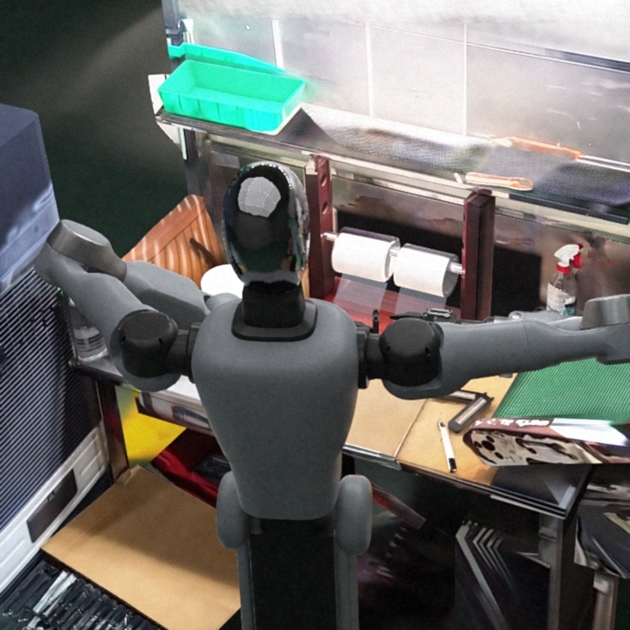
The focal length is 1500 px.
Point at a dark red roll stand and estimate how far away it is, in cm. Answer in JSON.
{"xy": [475, 242], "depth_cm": 311.5}
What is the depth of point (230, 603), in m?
3.298
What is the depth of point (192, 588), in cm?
333.8
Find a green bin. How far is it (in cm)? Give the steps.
Location: (235, 105)
Edges: (159, 85), (299, 109)
Size in the image = sqrt((299 - 159)^2 + (109 - 85)^2) = 142 px
Actual size: about 31.8 cm
Depth = focal length * actual size / size in the image = 1500 * 31.8 / 142 = 335.9 cm
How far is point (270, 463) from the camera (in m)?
2.502
